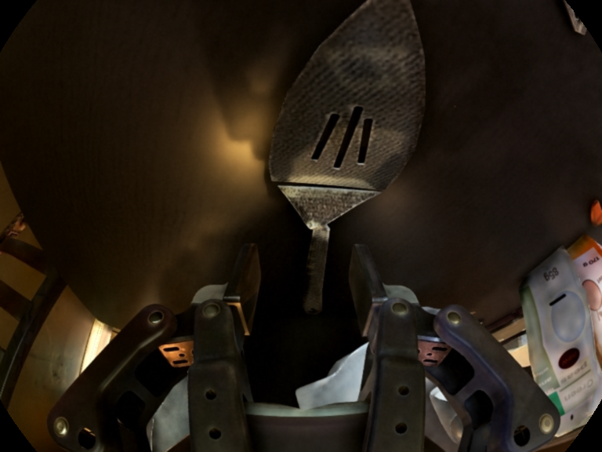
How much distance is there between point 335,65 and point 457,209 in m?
0.125

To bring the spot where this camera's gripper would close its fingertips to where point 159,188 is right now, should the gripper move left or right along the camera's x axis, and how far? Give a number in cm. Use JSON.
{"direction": "left", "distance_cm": 8.4}

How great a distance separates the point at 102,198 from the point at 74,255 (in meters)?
0.147

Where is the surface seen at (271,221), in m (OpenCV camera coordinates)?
(-0.018, -0.003, 0.142)

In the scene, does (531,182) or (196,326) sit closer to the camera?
(196,326)

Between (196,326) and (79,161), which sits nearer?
(196,326)

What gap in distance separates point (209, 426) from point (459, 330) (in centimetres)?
7.0

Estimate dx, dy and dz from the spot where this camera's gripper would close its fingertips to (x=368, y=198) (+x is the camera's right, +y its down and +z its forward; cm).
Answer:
(3.4, -3.0, 0.9)

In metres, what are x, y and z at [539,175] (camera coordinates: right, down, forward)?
(0.164, -0.035, 0.103)

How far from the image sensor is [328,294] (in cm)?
21.6

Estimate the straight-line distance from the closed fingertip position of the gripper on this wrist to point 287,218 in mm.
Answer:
34

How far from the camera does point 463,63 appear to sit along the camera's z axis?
2.67 inches

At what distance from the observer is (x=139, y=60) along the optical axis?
0.223ft

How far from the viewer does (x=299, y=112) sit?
0.072 m

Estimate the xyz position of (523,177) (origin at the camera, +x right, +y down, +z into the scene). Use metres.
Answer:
(0.146, -0.032, 0.107)

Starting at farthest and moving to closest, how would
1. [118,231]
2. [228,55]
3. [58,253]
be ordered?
[58,253]
[118,231]
[228,55]

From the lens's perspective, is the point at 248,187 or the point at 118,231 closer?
the point at 248,187

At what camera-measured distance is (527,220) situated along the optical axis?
0.136 m

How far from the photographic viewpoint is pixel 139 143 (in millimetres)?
99

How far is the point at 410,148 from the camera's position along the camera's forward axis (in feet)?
0.285

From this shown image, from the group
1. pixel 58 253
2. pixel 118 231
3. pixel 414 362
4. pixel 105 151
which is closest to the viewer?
pixel 414 362

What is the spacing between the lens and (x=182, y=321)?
6.8 cm

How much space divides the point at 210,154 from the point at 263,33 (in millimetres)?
62

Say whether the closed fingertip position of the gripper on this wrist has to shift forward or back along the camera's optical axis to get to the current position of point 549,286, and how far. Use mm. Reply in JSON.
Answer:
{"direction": "forward", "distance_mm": 53}

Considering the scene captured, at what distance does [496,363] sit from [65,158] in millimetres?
232

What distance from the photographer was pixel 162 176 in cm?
11.5

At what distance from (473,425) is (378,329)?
49 millimetres
